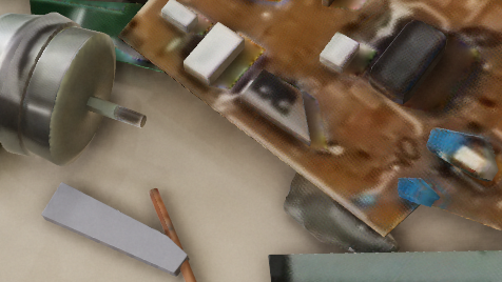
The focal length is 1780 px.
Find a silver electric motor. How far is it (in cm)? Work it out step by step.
Location: (22, 67)
Endpoints: (3, 13), (3, 147)
Size in pixels = 147 - 13 = 134 px
Physical size ≈ 7.5 cm
Depth = focal length × physical size / size in pixels = 1780 × 7.5 / 134 = 99.6 cm
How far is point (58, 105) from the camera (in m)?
0.966
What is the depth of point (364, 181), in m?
0.963
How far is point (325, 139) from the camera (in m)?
0.972
